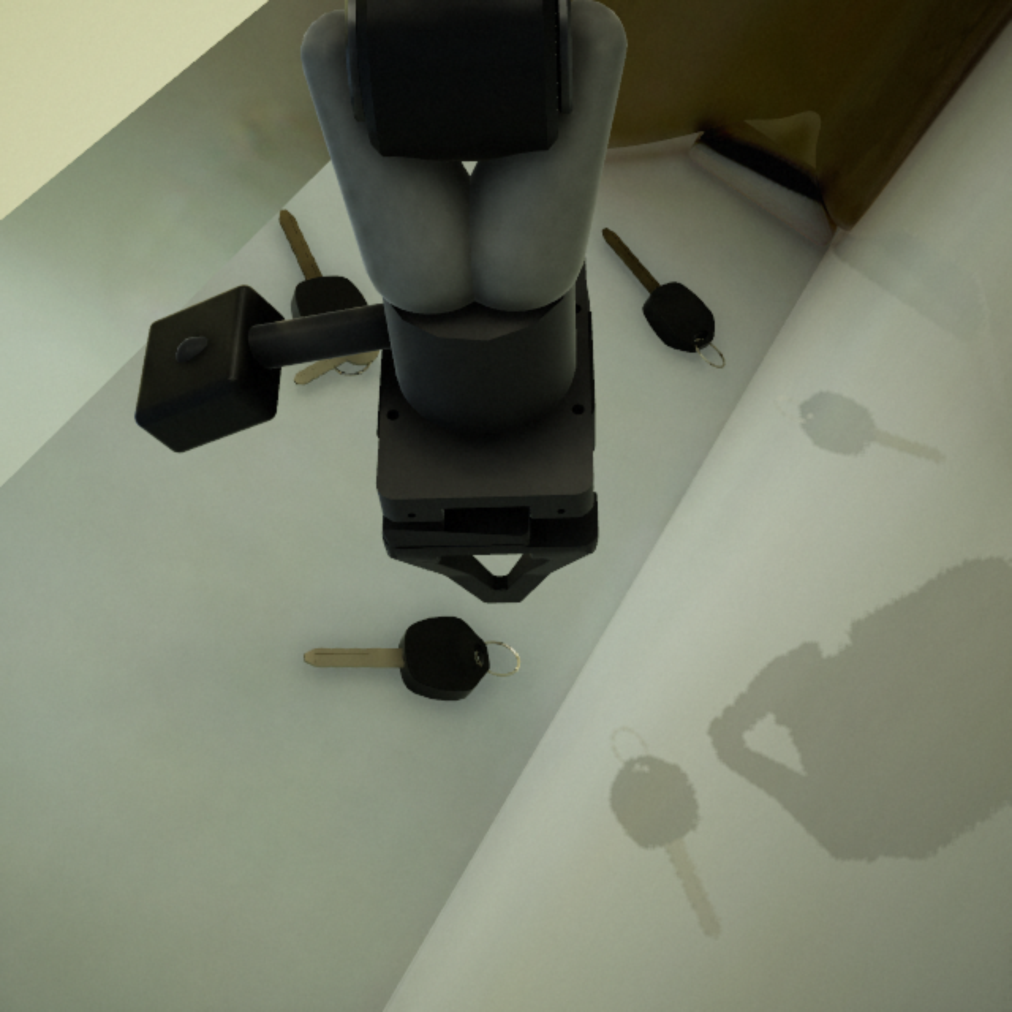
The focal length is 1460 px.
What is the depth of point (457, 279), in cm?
40.0
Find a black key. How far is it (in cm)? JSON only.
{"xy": [438, 672], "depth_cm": 58.3}
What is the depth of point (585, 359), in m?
0.456
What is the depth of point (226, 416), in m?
0.448
